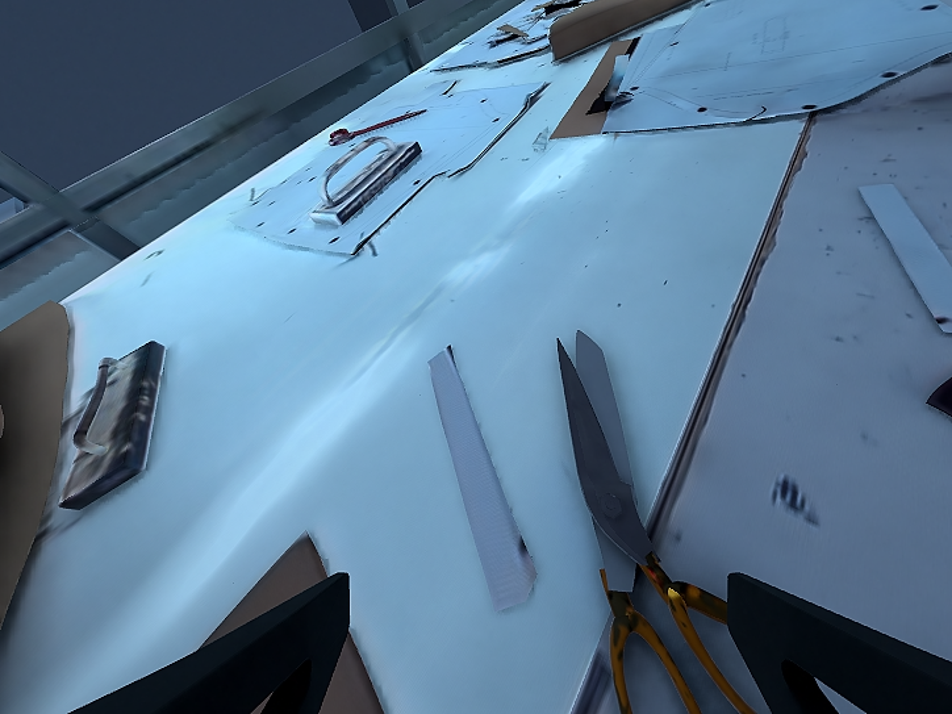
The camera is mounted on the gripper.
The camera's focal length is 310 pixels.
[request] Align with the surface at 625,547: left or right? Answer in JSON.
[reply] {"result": "right"}
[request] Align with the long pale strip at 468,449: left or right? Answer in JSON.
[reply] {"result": "left"}
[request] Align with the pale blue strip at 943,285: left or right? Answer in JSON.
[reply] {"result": "right"}
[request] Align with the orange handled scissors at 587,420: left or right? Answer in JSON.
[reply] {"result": "right"}
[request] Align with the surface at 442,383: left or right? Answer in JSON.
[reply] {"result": "left"}
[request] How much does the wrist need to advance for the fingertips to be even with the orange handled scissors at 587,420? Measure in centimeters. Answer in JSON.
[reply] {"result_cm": 15.8}
